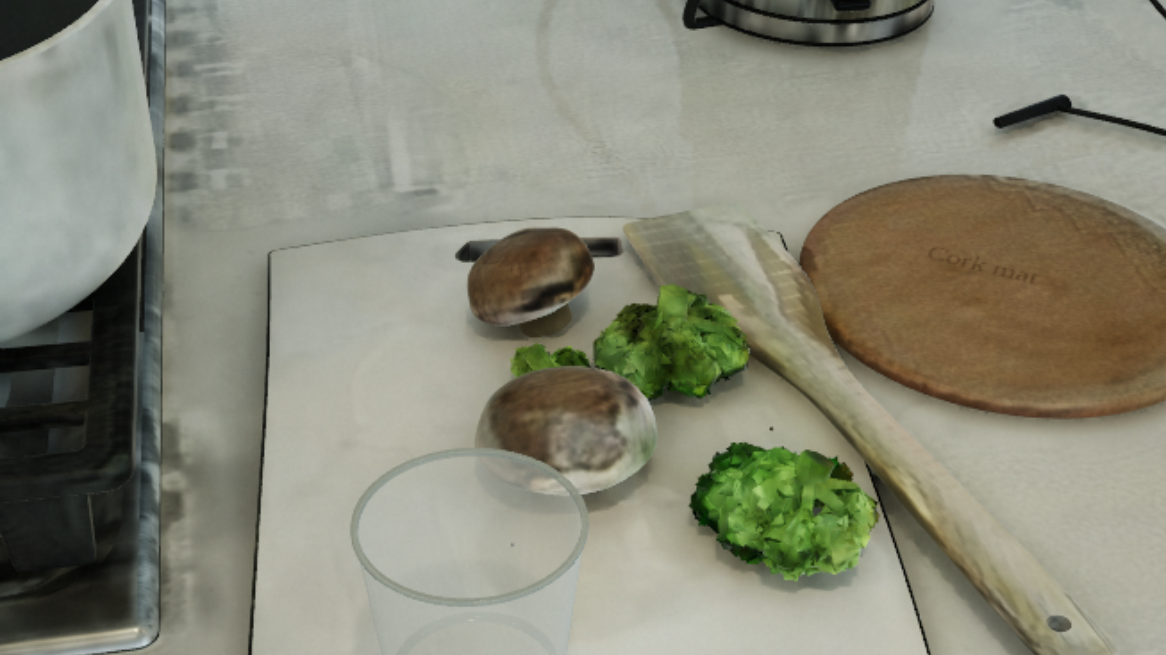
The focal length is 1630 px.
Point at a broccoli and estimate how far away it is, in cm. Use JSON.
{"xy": [645, 343], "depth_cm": 61.7}
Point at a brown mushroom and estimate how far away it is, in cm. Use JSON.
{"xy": [525, 259], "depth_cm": 63.3}
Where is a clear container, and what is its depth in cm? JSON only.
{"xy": [454, 607], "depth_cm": 44.3}
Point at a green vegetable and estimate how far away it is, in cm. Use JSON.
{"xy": [777, 527], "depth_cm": 53.8}
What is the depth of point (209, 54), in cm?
86.2
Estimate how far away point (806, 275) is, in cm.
69.1
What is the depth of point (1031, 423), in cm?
64.4
